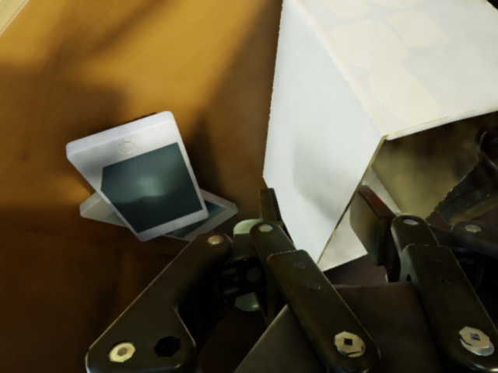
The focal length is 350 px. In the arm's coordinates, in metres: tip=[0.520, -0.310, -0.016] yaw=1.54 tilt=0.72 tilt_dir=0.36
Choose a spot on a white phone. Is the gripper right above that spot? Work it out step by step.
White phone: at (124, 158)
Going straight down, the gripper lands at: (259, 108)
Gap right in the image ~ -0.078 m
Gap up in the image ~ 0.011 m (measured in the arm's xy plane; from this camera angle, the point appears below the landing spot)
Image right, in the arm's axes = (cos(yaw), sin(yaw)) = (cos(1.54), sin(1.54)) = (0.031, 1.000)
Image up, in the arm's axes = (-sin(yaw), cos(yaw)) = (-1.000, 0.031)
Move = gap right * image right + gap up * image up = -0.078 * (0.031, 1.000) + 0.011 * (-1.000, 0.031) = (-0.013, -0.078) m
Goal = tip + move = (0.520, -0.310) + (-0.013, -0.078) = (0.507, -0.388) m
Distance to move = sqrt((-0.013)**2 + (-0.078)**2) = 0.079 m
Lined up (within 0.02 m)? 0.079 >= 0.02, so no
